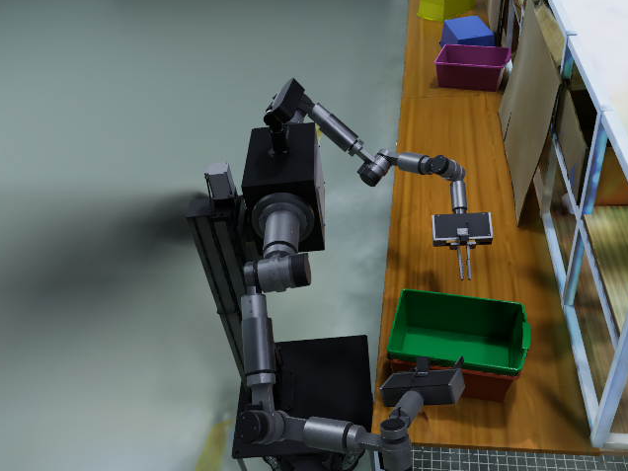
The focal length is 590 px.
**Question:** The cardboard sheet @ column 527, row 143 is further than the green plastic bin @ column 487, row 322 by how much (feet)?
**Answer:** 1.3

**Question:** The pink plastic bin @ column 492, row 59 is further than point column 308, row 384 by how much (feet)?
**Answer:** 2.0

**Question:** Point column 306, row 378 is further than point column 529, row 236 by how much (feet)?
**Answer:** 1.0

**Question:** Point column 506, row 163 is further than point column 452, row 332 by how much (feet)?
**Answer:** 2.2

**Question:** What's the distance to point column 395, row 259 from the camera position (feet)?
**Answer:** 6.4

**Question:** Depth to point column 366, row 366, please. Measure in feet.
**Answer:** 7.4

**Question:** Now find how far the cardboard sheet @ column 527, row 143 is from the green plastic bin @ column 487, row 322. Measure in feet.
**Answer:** 2.4

